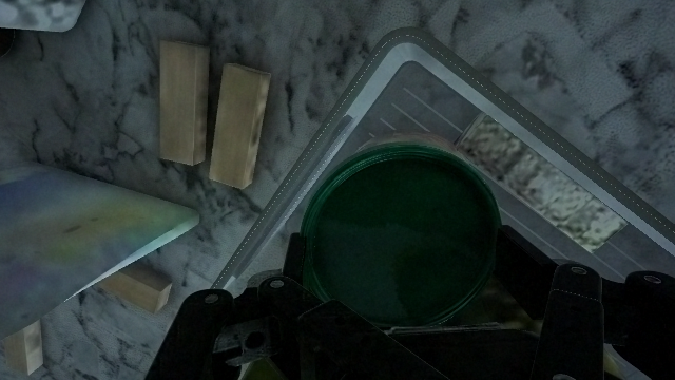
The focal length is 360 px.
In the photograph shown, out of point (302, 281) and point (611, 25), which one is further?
point (611, 25)

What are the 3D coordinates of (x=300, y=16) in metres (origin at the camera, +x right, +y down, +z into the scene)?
(-0.022, -0.102, 0.213)

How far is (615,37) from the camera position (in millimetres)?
187

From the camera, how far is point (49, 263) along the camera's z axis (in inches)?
7.22

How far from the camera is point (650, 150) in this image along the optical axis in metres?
0.199

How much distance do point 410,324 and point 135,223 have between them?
0.597 feet

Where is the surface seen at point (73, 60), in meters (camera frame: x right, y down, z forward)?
(-0.183, -0.089, 0.252)

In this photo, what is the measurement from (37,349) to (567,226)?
459 mm

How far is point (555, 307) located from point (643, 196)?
170 mm

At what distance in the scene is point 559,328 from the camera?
83 millimetres

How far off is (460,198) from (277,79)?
138mm

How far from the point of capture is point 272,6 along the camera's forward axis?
0.705ft

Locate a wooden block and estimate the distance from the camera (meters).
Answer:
(174, 88), 0.226 meters

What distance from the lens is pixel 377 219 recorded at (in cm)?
15.1

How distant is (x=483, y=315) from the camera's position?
162 millimetres

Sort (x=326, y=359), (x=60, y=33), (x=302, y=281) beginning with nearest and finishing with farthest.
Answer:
(x=326, y=359) → (x=302, y=281) → (x=60, y=33)

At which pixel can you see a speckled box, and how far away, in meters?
(517,157), 0.193 meters

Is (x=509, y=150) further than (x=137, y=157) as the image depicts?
No

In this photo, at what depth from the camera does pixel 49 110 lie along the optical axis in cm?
26.8
